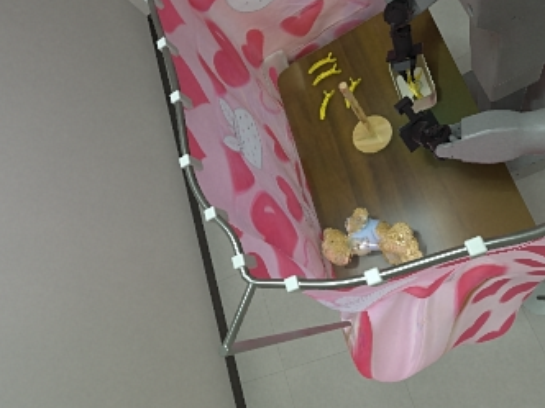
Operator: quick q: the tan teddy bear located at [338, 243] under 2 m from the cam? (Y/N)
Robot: Y
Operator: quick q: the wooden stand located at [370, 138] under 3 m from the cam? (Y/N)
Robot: Y
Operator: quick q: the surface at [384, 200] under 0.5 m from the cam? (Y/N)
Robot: N
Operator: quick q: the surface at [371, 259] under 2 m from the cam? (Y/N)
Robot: Y
